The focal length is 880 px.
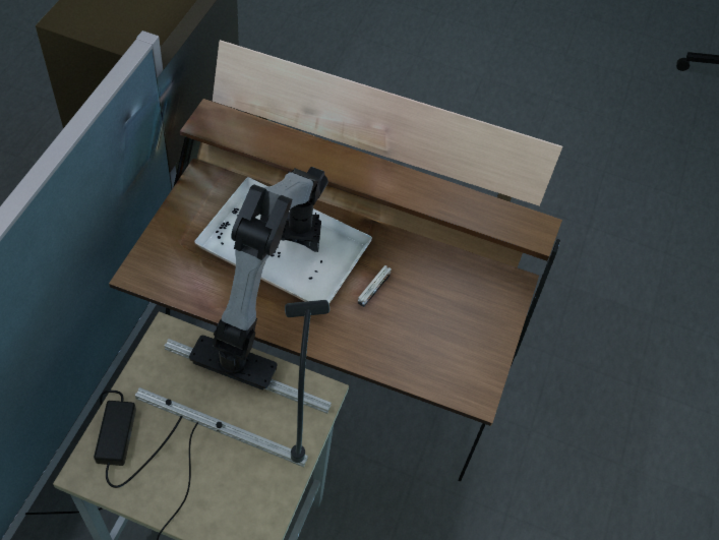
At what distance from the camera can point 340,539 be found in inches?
103.52

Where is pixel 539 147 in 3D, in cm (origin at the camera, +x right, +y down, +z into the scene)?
(45.5, -30.9, 222.5)

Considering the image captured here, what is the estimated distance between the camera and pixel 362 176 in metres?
2.288

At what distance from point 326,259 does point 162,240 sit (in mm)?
426

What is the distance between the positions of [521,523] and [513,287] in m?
0.848

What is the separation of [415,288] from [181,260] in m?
0.597

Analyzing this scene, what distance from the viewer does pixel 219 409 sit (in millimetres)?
2041

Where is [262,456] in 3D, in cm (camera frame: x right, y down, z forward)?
(-21.7, 41.7, 198.9)

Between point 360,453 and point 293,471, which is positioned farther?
point 360,453

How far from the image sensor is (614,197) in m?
3.460

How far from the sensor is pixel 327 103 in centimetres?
232.4

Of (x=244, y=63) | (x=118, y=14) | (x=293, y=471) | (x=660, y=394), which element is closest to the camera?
(x=293, y=471)

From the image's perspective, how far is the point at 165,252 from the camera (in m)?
2.240

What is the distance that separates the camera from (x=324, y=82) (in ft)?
7.527

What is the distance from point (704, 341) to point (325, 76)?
172.5 centimetres

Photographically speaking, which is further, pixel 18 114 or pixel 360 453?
pixel 18 114

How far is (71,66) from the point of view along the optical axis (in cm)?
252.8

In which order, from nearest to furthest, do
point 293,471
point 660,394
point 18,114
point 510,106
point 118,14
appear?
point 293,471, point 118,14, point 660,394, point 18,114, point 510,106

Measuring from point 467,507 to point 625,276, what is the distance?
3.607 ft

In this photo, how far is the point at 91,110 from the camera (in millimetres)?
2128

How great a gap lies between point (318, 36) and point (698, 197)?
5.647 feet

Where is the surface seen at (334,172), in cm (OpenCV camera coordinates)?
(-6.6, -25.4, 228.8)

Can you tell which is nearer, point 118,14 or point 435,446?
point 118,14
